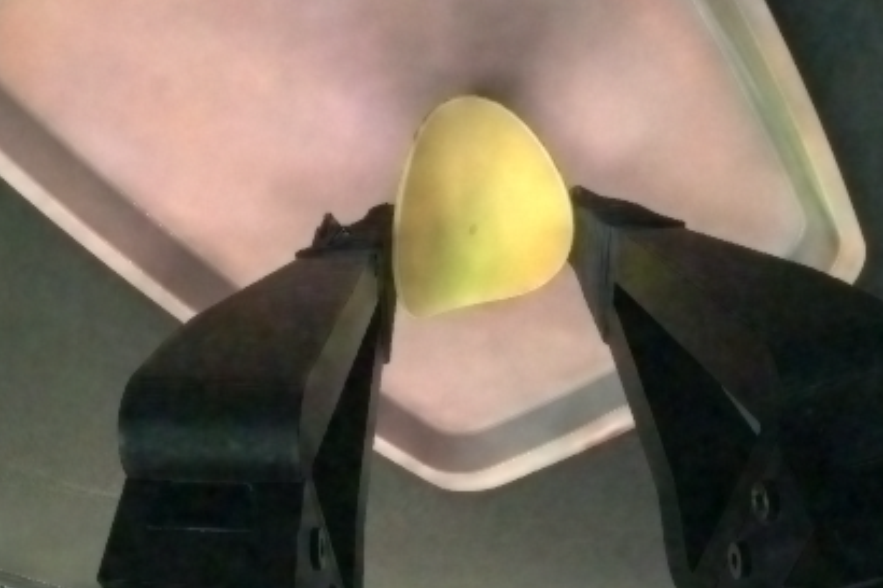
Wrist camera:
Q: depth from camera for the chip
Report lengths in cm. Number only.
A: 13.6
Q: How wide is the chip from the gripper's point of view? Report lengths in cm. Number only.
A: 3.1
